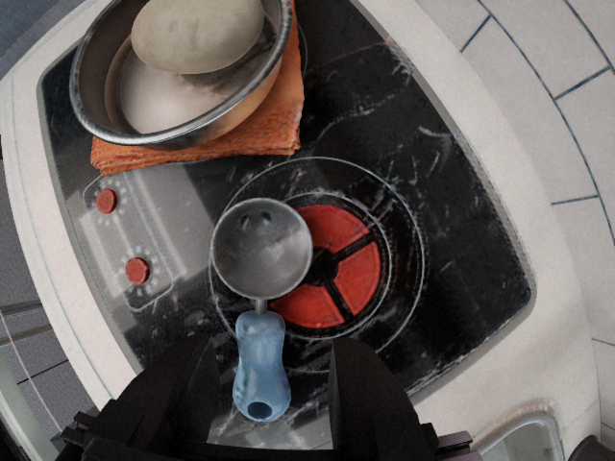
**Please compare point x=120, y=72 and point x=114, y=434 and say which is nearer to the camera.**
Point x=114, y=434 is nearer.

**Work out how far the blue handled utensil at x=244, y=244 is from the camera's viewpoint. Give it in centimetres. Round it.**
Roughly 12 cm.

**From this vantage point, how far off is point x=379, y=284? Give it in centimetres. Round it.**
It's 12 cm away.

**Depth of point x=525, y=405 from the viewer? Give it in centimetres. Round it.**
It's roughly 12 cm from the lens.

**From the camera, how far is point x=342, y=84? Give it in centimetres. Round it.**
The camera is 12 cm from point x=342, y=84.

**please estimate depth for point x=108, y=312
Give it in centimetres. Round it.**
That's 12 cm.

